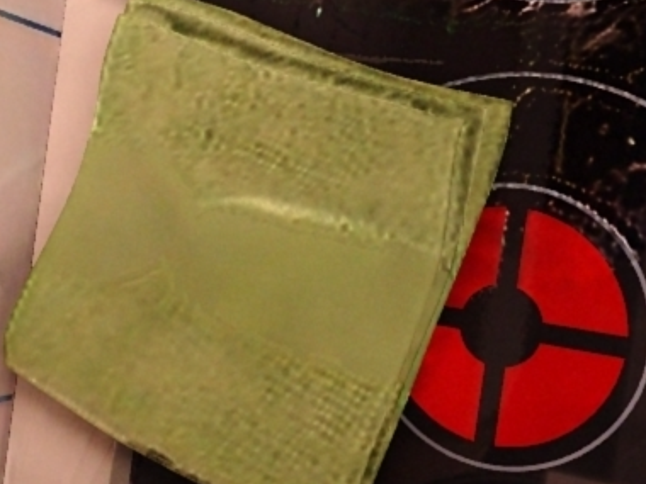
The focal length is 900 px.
**Please tell me the depth of the green cloth at (196, 245) as seen from the camera.
(A) 208 mm
(B) 129 mm**
(A)

**Compute the norm of the vector from the green cloth at (196, 245) to pixel (2, 177).
(A) 59 mm
(B) 100 mm
(C) 170 mm
(D) 290 mm**
(A)

**From pixel (531, 304), how far is pixel (359, 34)?
(A) 143 mm
(B) 71 mm**
(B)

